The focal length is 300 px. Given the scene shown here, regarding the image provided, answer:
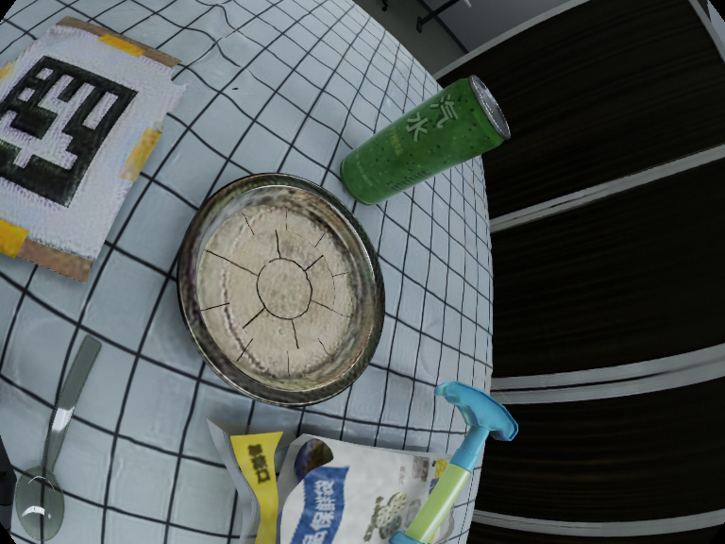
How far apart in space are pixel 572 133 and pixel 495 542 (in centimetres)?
114.9

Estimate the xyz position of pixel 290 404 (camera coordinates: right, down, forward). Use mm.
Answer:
(-36, 66, 139)

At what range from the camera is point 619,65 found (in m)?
0.434

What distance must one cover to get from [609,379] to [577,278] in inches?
9.50

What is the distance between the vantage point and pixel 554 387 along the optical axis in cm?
46.7

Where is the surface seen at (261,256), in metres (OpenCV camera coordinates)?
(-0.058, -0.009, 0.168)

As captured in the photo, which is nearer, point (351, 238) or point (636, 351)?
point (351, 238)

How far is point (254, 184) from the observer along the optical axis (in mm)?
154

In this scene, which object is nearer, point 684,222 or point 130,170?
point 130,170

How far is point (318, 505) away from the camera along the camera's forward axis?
13.5cm

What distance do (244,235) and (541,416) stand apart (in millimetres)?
622

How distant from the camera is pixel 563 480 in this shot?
48.5cm

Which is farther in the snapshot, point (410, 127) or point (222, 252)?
point (410, 127)

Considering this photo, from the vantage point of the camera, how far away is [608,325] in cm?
44.6

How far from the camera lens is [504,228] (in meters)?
0.799

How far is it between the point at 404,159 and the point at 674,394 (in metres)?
0.603

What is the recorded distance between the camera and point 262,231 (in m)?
0.172
